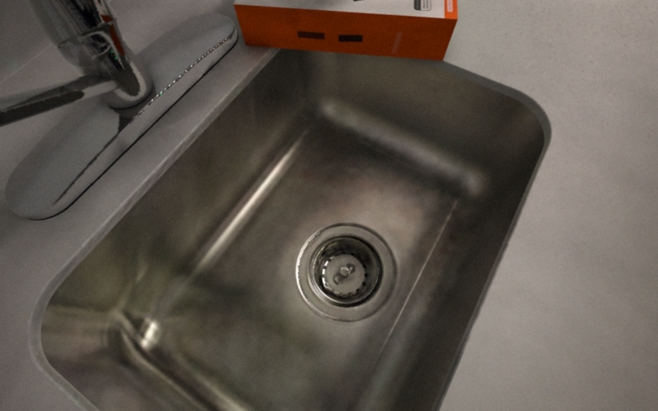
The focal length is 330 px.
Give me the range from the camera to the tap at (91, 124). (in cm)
26.8 centimetres
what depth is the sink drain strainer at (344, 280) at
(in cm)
40.9 centimetres
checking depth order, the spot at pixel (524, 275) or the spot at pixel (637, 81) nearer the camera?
The spot at pixel (524, 275)
